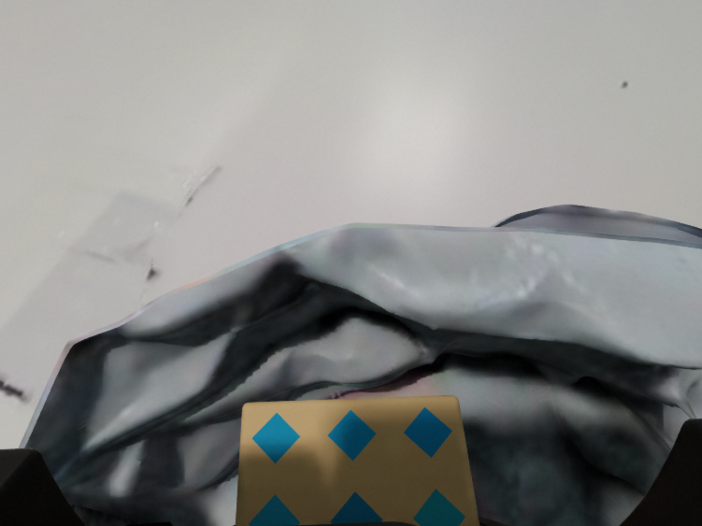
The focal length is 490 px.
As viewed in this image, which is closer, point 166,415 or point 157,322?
point 157,322

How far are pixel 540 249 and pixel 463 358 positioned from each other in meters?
0.145

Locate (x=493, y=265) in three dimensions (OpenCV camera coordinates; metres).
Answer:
(0.041, 0.001, 0.145)

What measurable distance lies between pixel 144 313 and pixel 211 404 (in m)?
0.063

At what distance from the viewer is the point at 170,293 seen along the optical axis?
14.6 cm

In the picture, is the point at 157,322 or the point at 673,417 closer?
the point at 157,322

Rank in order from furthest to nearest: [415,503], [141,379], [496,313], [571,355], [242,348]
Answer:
[571,355], [242,348], [141,379], [496,313], [415,503]

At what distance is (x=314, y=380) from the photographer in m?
0.230

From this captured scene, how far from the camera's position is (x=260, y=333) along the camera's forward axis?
192 millimetres

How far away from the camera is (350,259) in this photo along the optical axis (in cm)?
15.6

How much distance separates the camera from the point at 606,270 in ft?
0.476

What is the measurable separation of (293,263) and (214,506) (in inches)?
6.07

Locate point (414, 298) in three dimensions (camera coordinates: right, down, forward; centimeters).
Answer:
(1.9, 1.1, 14.5)

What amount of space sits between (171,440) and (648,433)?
8.16 inches

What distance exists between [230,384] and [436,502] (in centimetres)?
10.5

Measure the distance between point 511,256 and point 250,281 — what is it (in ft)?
0.260

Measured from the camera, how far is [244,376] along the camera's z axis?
20.2 centimetres

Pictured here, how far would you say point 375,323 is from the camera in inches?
8.99

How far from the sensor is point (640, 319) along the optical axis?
13.3 centimetres

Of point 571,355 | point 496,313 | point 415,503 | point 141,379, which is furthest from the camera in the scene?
point 571,355

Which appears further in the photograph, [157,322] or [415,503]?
[157,322]

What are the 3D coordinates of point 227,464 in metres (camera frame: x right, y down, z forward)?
(-0.058, 0.095, 0.228)

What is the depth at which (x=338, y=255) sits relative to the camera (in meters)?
0.153
